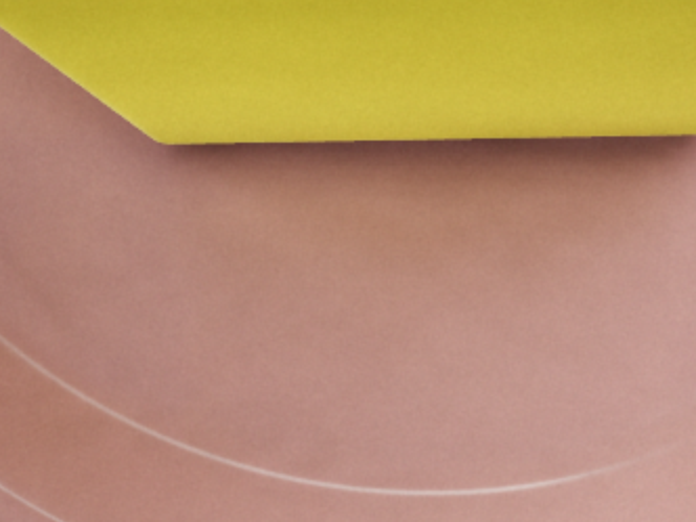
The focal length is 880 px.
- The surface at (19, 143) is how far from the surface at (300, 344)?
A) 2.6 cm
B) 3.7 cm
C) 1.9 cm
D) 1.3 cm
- B) 3.7 cm
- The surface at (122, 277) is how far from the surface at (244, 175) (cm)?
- 1.7 cm
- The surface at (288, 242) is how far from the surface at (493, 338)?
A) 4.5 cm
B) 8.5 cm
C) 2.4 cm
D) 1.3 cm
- C) 2.4 cm
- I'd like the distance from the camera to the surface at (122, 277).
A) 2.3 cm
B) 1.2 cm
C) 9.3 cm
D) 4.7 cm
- C) 9.3 cm
